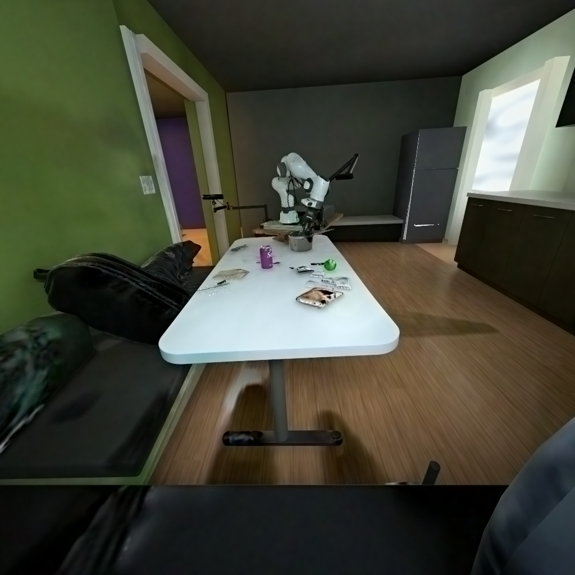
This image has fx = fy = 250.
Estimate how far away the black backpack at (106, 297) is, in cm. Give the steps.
Real size ≈ 32.3 cm
Opposite edges: (93, 328), (123, 259)
Apparent size = √((123 - 93)² + (328 - 259)²) = 75 px
Distance from the camera = focal length × real size / apparent size = 250 × 32.3 / 75 = 107.7 cm
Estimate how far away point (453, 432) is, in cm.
125.2
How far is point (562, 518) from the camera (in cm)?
23.6
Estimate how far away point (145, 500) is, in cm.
59.8
